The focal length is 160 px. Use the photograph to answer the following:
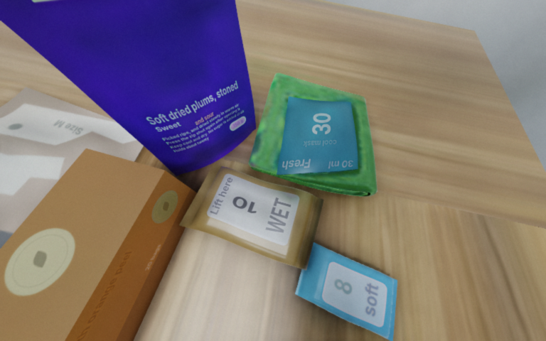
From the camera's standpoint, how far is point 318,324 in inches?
5.97

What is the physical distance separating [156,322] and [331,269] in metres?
0.163

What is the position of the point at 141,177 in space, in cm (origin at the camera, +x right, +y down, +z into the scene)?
(-9.3, 0.5, 11.5)

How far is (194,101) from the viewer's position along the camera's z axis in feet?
0.470

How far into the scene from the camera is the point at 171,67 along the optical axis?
118mm

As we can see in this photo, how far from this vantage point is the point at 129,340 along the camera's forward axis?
0.437ft

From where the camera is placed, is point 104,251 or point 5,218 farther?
point 5,218

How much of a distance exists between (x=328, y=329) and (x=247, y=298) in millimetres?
80

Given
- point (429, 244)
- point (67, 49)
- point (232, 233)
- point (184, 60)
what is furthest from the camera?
point (429, 244)

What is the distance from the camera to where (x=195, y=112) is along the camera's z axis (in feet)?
0.493

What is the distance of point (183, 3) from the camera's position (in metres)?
0.100

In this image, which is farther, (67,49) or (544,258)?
(544,258)

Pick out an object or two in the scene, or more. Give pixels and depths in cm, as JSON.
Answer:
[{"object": "green rectangular slab", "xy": [357, 185], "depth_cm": 17.8}, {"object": "brown packet", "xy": [246, 202], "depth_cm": 15.8}, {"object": "teal flat packet", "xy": [306, 137], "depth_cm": 19.0}, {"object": "light blue pack", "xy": [345, 293], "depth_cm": 14.6}]

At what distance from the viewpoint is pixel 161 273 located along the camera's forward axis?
15.3 centimetres

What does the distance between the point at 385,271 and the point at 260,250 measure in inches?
5.41

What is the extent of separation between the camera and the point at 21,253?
3.67 inches

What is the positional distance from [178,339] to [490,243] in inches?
13.66

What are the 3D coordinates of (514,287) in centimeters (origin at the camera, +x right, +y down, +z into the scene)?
(26.0, 12.6, 17.6)
